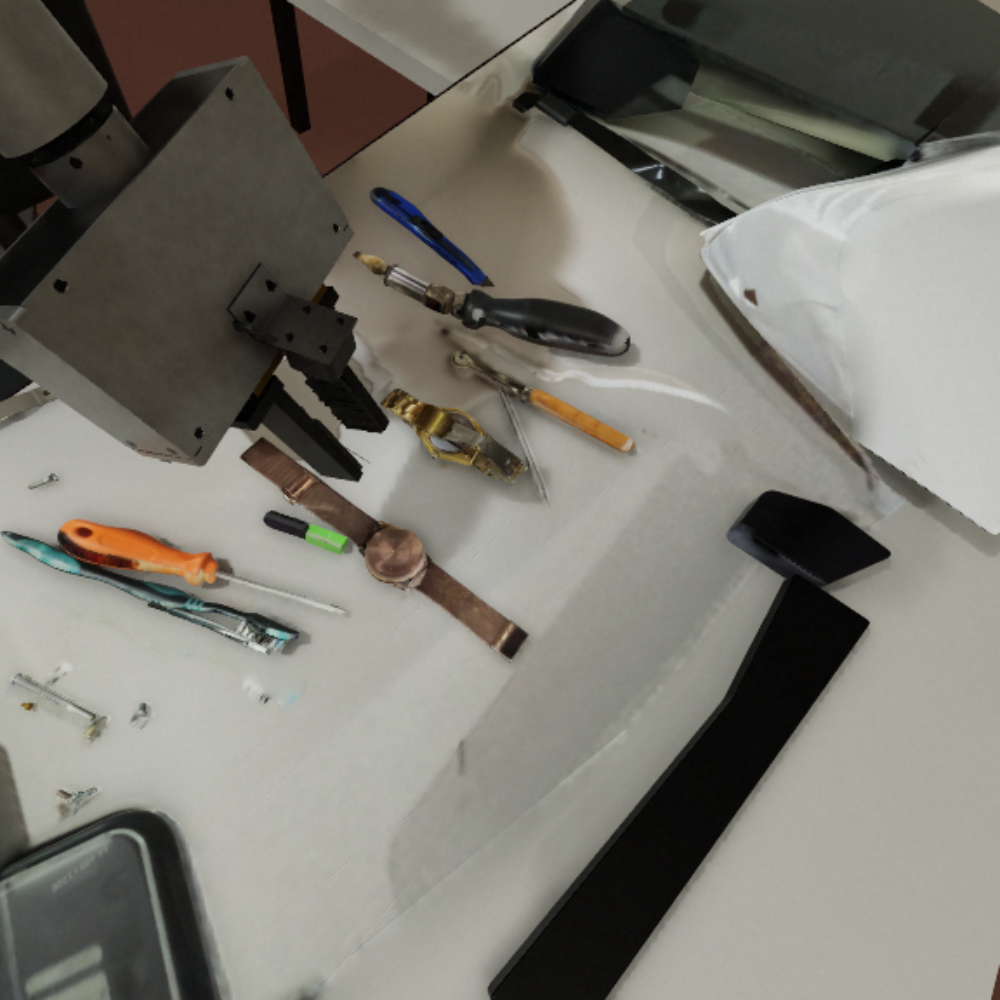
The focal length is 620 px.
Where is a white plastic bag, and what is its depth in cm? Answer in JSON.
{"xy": [941, 297], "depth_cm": 40.9}
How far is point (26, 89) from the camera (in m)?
0.185
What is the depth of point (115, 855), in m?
0.304
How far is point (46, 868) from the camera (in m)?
0.298
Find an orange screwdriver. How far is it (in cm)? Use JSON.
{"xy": [110, 546], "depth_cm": 35.9}
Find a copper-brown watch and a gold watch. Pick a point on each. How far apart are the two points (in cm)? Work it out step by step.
Copper-brown watch: pixel (398, 546), depth: about 40.0 cm
Gold watch: pixel (459, 434), depth: about 43.5 cm
Offset in the image plane: about 8.4 cm
Depth offset = 43.5 - 40.0 = 3.5 cm
Total distance = sqrt(offset in the image plane^2 + depth offset^2) = sqrt(8.4^2 + 3.5^2) = 9.1 cm
